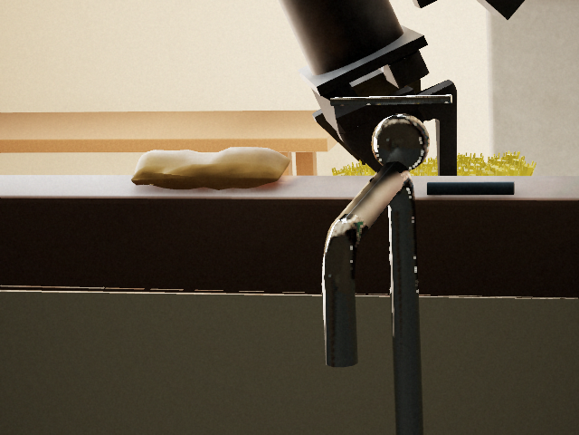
nearer item, the spot at (273, 174) vs the spot at (563, 54): The spot at (273, 174).
the spot at (419, 70) → the dark flat bar seen at (505, 186) length: 15 centimetres.
spatial distance the spot at (563, 54) to the spot at (381, 111): 83 centimetres.
the dark flat bar seen at (505, 186) camera range: 103 centimetres.
sensor-to-spot at (328, 37) distance: 113 centimetres.
the spot at (328, 37) to the spot at (425, 98) dist: 18 centimetres.
straight-line distance the spot at (273, 174) to the spot at (450, 159): 11 centimetres.
distance from camera to the spot at (419, 70): 115 centimetres.
